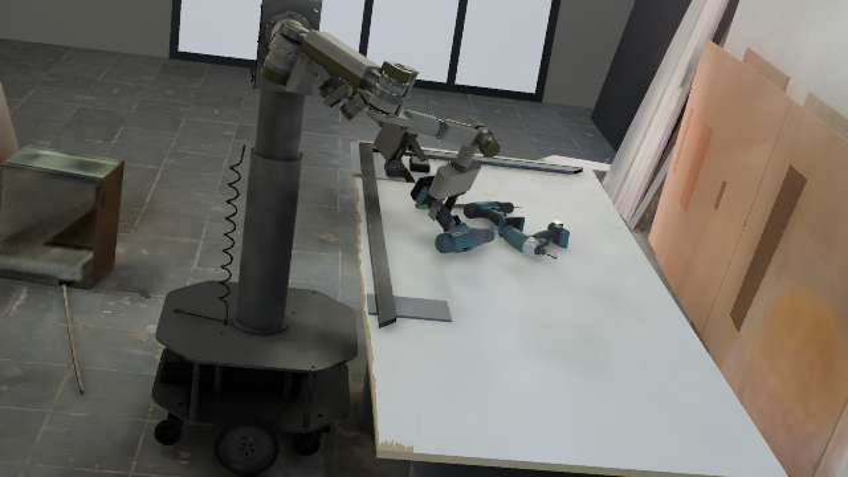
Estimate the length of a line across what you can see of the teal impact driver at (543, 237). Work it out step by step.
Actual size ≈ 20.1 cm
Edges: (503, 231), (568, 241)
Apparent size = √((568 - 503)² + (241 - 231)²) = 66 px
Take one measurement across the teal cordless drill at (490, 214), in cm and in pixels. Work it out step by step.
Actual size ≈ 19.4 cm
Edges: (463, 213), (524, 217)
Apparent size = √((524 - 463)² + (217 - 213)²) = 61 px
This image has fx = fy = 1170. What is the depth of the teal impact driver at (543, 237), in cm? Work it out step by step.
Distance = focal length × actual size / apparent size = 1170 × 20.1 / 66 = 356.3 cm
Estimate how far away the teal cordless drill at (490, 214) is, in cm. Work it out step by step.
Distance = focal length × actual size / apparent size = 1170 × 19.4 / 61 = 372.1 cm
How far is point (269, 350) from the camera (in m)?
3.57
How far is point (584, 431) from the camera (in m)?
2.46
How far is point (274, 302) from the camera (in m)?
3.64
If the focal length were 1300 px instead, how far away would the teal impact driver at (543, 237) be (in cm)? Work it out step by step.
Distance = focal length × actual size / apparent size = 1300 × 20.1 / 66 = 395.9 cm
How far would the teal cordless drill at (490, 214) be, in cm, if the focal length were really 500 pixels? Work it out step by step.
Distance = focal length × actual size / apparent size = 500 × 19.4 / 61 = 159.0 cm
